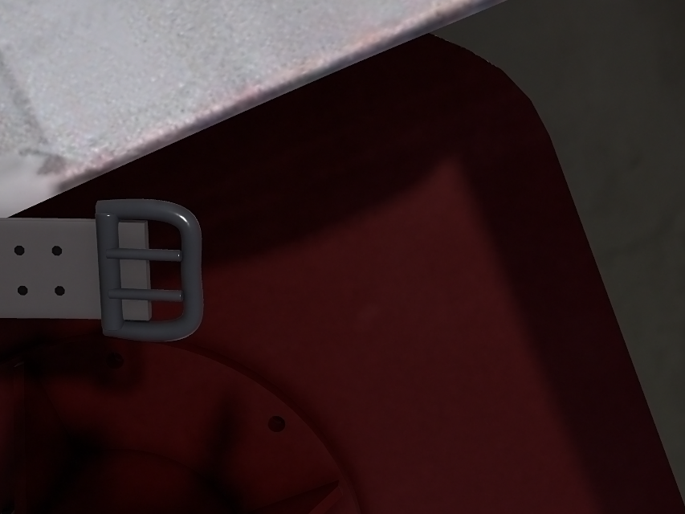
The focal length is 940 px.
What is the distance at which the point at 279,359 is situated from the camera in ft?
1.563

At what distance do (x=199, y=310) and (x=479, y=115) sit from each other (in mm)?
264

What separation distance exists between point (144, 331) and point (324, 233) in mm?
256

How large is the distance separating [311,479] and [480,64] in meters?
0.223

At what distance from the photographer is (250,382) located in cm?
47.0

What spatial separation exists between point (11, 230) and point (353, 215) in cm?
26.5

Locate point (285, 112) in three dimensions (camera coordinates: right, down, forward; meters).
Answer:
(-0.027, -0.068, 0.442)

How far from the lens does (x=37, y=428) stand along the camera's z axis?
17.97 inches

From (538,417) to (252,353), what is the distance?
0.149 metres

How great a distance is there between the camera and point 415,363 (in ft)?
1.552

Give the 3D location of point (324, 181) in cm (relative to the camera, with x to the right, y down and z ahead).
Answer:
(-0.9, -3.6, 45.0)

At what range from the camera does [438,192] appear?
0.448 meters

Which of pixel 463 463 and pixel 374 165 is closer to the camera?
pixel 374 165

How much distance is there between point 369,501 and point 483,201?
17.1 centimetres

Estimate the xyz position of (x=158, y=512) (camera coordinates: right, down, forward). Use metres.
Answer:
(-0.086, 0.119, 0.438)

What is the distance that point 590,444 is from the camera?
480 mm

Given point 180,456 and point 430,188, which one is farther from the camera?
point 180,456

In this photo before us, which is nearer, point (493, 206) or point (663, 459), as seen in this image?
point (493, 206)

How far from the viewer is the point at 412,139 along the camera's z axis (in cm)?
44.2

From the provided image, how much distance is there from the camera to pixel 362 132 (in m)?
0.443

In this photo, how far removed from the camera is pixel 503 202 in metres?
0.448
